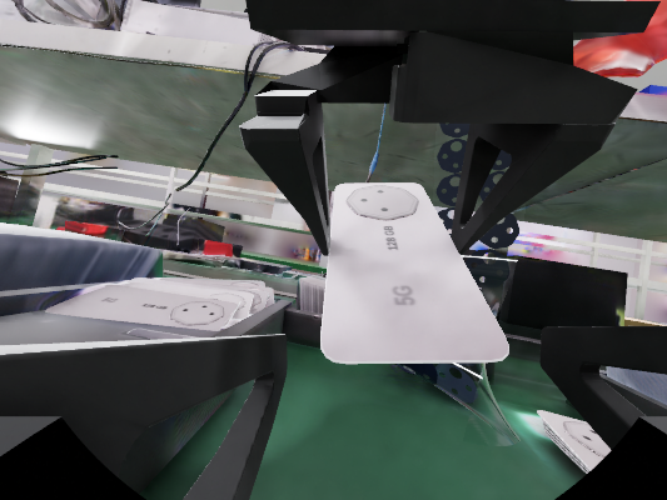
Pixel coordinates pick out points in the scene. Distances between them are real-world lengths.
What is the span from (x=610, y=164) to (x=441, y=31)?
675 mm

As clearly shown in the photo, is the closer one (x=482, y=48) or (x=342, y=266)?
(x=482, y=48)

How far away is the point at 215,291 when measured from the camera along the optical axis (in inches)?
14.81

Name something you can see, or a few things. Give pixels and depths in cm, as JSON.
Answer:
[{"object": "clear film strip", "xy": [469, 389], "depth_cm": 20.1}, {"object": "white card", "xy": [386, 241], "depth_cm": 14.8}]

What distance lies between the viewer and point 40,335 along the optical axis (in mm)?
213

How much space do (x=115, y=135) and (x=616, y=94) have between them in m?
1.232

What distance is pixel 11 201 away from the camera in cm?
124.7

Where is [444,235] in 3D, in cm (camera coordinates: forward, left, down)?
(15.0, -7.2, -0.9)

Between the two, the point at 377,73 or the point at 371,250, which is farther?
the point at 371,250

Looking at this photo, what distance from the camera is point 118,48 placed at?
470 millimetres

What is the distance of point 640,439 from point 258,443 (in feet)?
0.241

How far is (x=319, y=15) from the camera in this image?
2.47 inches

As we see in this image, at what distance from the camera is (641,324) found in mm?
964

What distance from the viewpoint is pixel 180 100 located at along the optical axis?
57.7 cm

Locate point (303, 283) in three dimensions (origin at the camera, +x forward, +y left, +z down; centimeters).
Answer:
(39.3, 4.2, 5.4)

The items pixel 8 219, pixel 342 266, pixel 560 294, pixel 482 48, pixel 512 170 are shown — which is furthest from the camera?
pixel 8 219

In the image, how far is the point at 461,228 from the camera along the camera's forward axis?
0.439 ft
